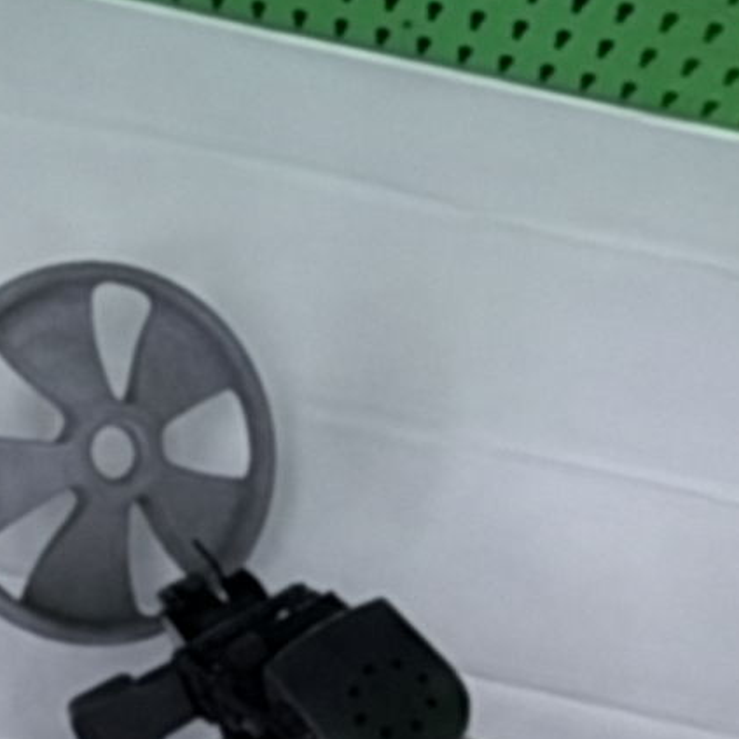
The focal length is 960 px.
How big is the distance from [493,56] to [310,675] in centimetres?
91.2

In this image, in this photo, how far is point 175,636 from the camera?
25.07 inches

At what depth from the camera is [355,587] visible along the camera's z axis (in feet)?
2.938

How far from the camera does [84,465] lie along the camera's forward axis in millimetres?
689

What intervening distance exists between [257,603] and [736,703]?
20.72 inches

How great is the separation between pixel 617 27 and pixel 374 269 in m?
0.389

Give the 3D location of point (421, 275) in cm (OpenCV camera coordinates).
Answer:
(5.5, -10.1, 107.9)

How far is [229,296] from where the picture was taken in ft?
3.347

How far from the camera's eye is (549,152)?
47.11 inches

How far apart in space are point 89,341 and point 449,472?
0.401 m

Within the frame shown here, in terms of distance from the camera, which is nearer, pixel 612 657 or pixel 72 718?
pixel 72 718

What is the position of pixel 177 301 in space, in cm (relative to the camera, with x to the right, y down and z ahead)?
(-15.4, -5.4, 76.4)

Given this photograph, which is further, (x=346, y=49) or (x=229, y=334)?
(x=346, y=49)

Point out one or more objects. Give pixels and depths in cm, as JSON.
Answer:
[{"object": "gray spoked wheel", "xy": [30, 338], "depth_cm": 70.7}]

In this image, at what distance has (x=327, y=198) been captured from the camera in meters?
1.105

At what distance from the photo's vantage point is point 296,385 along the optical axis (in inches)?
38.79

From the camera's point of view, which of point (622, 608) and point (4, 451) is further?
point (622, 608)

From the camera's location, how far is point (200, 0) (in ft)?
3.876
